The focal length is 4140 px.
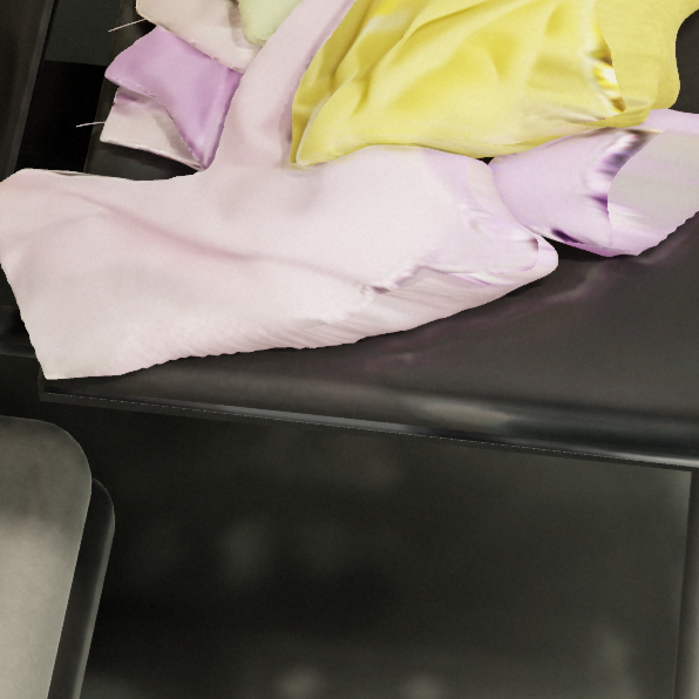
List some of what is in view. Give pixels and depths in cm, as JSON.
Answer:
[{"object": "light purple towel", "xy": [575, 177], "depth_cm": 245.4}, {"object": "yellow towel", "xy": [462, 49], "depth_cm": 241.0}, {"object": "large lilac towel", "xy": [250, 230], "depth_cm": 244.9}]

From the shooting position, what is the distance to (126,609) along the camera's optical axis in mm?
2881

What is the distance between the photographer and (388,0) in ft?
8.15

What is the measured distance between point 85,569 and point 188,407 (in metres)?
0.34

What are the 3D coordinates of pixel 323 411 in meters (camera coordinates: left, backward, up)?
(0.016, -2.462, -0.037)

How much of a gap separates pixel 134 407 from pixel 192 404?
0.126 feet

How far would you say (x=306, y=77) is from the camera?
2476 mm

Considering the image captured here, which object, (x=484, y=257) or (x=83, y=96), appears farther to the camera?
(x=83, y=96)

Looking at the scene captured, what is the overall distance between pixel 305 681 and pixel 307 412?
427mm

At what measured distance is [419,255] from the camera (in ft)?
7.94

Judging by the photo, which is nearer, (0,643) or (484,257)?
(484,257)

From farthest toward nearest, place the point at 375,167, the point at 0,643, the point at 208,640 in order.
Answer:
the point at 208,640, the point at 0,643, the point at 375,167

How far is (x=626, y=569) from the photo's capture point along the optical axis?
289.3cm

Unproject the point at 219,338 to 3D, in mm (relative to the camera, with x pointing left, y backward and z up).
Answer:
(77, -2450, 7)

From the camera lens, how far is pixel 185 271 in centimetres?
245.0

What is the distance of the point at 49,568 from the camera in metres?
2.69

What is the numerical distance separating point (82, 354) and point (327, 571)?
49.1cm

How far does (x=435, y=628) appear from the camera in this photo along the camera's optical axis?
112.96 inches
